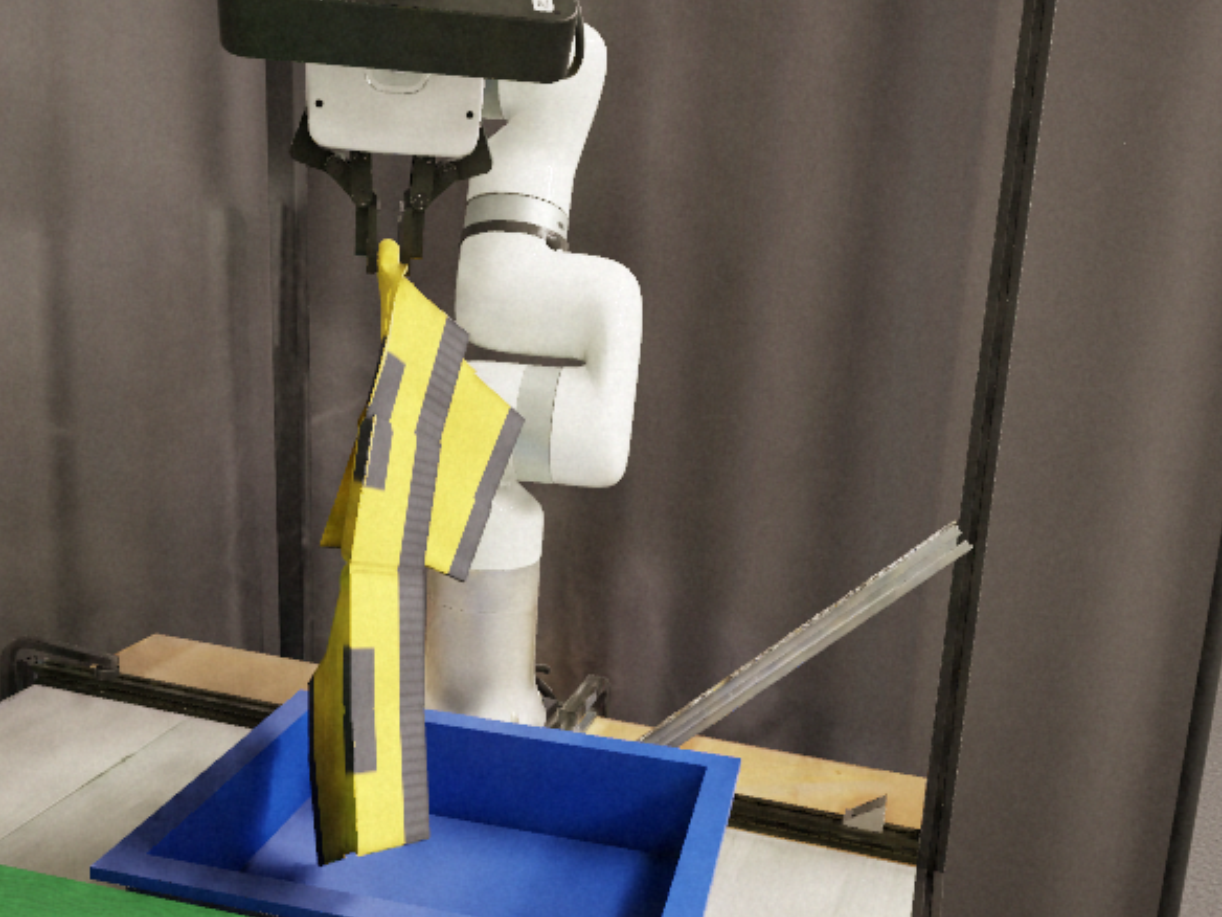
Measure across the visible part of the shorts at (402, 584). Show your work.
Physical size ≈ 30.9 cm
Endpoints: (349, 854), (454, 322)
Apparent size = √((454 - 349)² + (854 - 322)²) = 542 px
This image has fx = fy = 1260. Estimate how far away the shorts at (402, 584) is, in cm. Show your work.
Distance from the camera = focal length × physical size / apparent size = 1260 × 30.9 / 542 = 71.8 cm
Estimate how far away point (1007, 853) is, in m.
1.511
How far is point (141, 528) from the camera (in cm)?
132.1
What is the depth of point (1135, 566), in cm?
142.5
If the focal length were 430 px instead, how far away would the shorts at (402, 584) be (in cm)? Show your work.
Distance from the camera = focal length × physical size / apparent size = 430 × 30.9 / 542 = 24.5 cm
